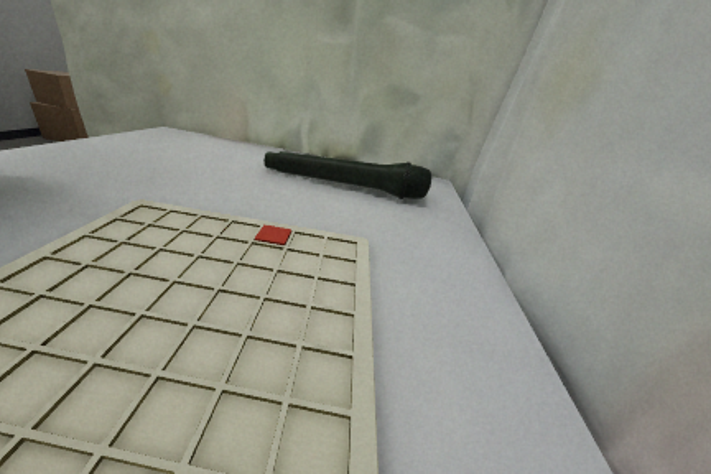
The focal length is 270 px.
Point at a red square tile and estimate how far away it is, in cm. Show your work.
Location: (265, 234)
Edges: (258, 232), (289, 237)
Apparent size = sqrt((289 - 258)^2 + (237 - 232)^2) = 31 px
True size: about 2.7 cm
Depth = focal length * true size / apparent size = 270 * 2.7 / 31 = 23.5 cm
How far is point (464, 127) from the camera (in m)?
0.433
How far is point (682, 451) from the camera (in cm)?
10.4
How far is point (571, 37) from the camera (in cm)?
21.2
